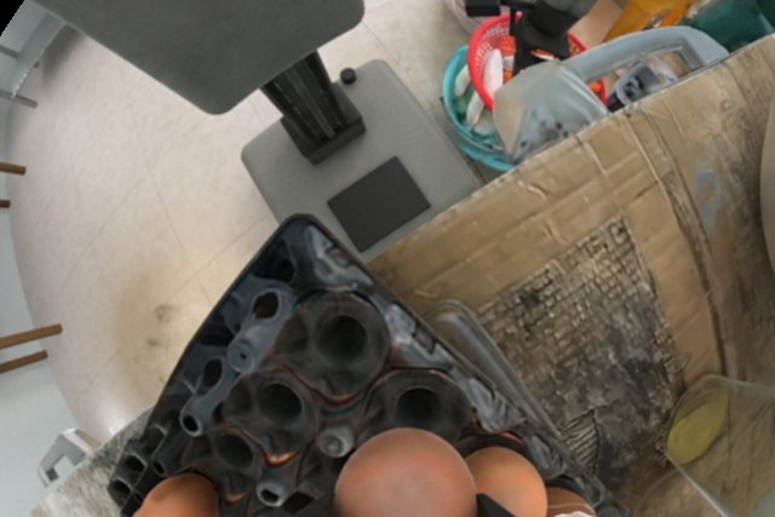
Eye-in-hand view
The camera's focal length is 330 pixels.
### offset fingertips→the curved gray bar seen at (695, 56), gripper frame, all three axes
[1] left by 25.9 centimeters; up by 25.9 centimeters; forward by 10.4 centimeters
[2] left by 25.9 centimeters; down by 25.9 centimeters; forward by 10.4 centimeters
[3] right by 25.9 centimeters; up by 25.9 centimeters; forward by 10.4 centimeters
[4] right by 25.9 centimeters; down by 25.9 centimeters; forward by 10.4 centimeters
[3]

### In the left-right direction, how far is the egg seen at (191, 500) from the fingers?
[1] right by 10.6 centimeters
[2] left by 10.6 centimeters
[2]

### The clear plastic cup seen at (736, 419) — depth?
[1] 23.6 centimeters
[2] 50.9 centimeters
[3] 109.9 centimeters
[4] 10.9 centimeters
[4]

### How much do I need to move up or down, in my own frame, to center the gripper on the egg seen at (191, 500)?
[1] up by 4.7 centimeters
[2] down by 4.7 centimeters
[2]

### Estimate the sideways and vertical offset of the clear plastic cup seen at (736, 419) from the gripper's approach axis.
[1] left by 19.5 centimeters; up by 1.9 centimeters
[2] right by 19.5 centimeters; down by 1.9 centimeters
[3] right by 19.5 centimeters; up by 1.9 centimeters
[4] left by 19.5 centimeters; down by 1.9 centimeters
[2]

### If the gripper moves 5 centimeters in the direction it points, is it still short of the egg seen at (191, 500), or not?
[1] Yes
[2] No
[2]

